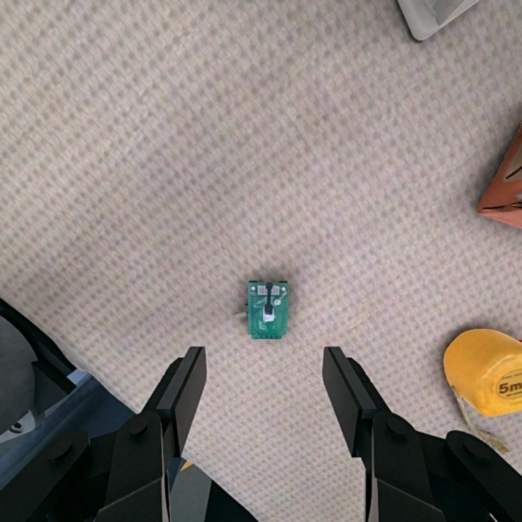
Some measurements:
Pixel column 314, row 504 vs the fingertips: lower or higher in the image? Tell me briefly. In the image, pixel column 314, row 504 appears lower than the fingertips.
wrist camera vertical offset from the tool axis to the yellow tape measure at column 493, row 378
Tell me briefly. Moving 55 mm down aligns it.
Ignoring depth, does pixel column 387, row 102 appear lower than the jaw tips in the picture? No.
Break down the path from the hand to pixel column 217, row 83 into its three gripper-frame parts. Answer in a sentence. The move is 34 mm left, 171 mm up and 87 mm forward.
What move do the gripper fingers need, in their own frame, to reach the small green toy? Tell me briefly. You'd move 3 mm right, 1 mm up and 56 mm forward.
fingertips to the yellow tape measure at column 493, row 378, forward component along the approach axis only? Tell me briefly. About 49 mm along the axis.
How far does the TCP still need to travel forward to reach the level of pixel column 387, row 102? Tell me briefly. 86 mm or so.
